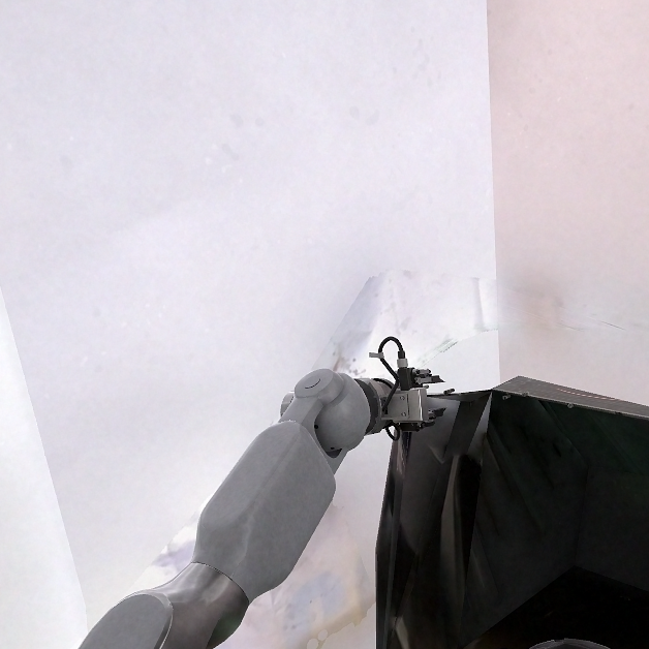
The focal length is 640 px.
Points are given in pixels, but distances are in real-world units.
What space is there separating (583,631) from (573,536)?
198 mm

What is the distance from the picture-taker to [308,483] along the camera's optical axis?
2.237 ft

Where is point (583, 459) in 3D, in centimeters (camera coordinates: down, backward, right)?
(26.5, -126.2, 50.9)

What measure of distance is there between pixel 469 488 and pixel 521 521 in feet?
0.60

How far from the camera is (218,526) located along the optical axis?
0.61m

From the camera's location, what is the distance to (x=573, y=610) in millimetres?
1179

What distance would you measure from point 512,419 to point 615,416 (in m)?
0.17

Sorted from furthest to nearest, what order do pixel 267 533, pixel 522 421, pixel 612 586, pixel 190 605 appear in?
pixel 612 586, pixel 522 421, pixel 267 533, pixel 190 605

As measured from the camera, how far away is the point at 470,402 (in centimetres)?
105.6

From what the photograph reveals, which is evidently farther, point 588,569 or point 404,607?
point 588,569

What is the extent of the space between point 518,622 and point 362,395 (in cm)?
66.7

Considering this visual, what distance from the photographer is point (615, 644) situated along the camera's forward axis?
3.593 feet

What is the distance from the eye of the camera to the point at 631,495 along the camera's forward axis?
48.26 inches

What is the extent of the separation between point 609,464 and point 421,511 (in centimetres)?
41.7

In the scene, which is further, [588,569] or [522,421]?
[588,569]

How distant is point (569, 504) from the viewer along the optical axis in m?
1.25

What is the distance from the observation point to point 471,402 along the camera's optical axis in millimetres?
1058

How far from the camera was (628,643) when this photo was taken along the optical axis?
3.597 feet

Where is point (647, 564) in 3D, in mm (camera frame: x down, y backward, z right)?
(455, -1216, 611)

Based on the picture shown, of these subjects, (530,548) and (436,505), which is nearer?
(436,505)

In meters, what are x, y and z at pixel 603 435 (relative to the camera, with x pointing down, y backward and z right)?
(0.203, -1.170, 0.507)

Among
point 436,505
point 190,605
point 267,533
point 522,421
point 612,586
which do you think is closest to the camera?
point 190,605

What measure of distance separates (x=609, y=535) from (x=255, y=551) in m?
0.92
